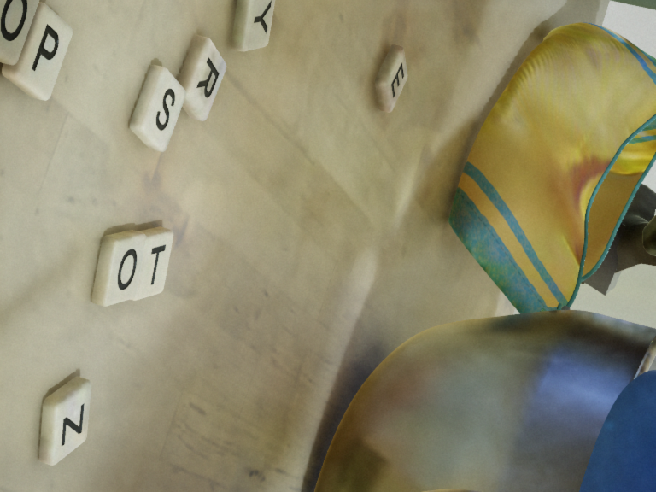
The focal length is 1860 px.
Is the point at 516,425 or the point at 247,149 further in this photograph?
the point at 516,425

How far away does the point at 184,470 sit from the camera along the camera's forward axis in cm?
60.4

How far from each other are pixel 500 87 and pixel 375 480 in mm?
237

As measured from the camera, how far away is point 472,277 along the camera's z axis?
0.905m

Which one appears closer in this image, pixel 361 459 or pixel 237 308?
pixel 237 308

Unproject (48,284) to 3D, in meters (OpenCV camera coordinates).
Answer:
(-0.072, 0.010, 0.479)

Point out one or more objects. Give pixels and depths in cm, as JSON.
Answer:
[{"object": "yellow packaging", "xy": [546, 164], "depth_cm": 84.6}]

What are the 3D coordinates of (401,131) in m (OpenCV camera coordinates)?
(0.029, -0.045, 0.735)

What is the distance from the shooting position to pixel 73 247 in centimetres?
48.8

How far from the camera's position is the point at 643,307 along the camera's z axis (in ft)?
7.198

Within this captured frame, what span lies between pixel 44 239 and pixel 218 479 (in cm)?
18.8

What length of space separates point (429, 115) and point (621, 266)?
273mm

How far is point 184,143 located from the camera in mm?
538

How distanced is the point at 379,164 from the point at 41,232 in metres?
0.268

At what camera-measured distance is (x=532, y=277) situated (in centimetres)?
82.2

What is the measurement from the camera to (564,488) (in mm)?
670

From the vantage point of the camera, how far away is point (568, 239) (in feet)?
2.761

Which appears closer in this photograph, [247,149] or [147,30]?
[147,30]
